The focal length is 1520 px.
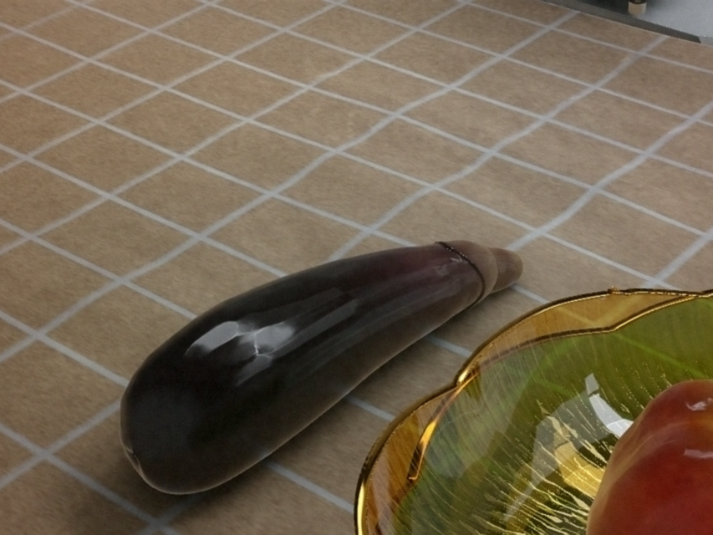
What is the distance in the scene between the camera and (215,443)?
41.4 centimetres

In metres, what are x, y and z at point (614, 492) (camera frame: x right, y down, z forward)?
(0.056, 0.049, 0.329)

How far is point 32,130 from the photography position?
617 millimetres

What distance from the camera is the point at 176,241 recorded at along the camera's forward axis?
54.7cm

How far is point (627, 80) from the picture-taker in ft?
2.151

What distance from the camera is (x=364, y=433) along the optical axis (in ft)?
1.497

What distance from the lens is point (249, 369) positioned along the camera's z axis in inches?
16.56

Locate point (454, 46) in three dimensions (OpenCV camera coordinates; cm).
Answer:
(4.4, -10.0, 68.4)

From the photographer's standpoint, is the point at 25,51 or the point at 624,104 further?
the point at 25,51

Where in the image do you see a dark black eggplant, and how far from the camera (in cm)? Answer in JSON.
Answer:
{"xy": [211, 374], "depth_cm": 41.6}

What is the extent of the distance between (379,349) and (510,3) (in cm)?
31.2

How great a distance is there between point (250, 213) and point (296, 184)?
27mm

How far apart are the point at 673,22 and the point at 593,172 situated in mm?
159

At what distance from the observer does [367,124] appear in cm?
61.9

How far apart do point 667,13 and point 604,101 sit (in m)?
0.104

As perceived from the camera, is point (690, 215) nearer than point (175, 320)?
No

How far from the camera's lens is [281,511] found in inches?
16.84

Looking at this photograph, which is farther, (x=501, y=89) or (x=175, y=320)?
(x=501, y=89)
